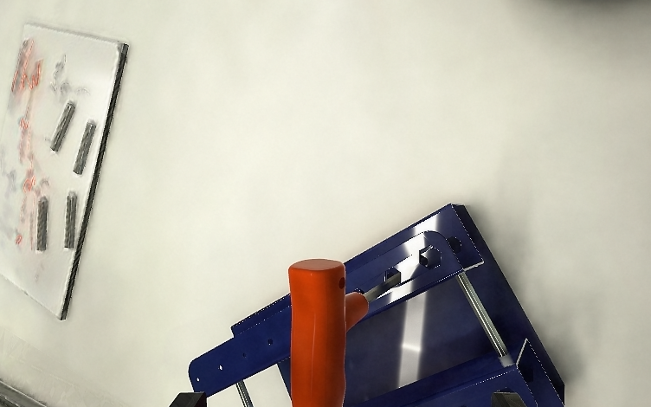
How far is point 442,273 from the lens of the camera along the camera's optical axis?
0.19 m

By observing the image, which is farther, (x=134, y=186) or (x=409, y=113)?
(x=134, y=186)

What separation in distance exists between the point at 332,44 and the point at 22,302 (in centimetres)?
48.2

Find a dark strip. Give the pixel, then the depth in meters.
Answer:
[86,145], 0.457 meters

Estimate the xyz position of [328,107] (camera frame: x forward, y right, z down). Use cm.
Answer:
(32.2, 0.3, -7.4)

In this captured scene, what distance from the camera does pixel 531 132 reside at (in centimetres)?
24.7

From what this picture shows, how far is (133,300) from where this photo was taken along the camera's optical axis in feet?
1.41

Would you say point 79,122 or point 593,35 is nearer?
point 593,35

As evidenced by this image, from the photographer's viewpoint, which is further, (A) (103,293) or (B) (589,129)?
(A) (103,293)

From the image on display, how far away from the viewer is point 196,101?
1.292ft

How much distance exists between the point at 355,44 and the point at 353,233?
141mm

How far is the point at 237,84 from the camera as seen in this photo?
0.37 meters

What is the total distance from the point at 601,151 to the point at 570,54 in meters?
0.06

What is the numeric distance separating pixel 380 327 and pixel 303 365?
155 mm

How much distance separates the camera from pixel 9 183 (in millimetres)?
542

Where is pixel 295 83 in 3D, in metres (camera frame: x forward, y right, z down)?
(0.338, -0.023, -0.097)

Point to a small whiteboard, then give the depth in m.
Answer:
(81, 71), 0.474 m

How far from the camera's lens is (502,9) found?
0.845ft

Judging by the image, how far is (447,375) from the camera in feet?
0.72
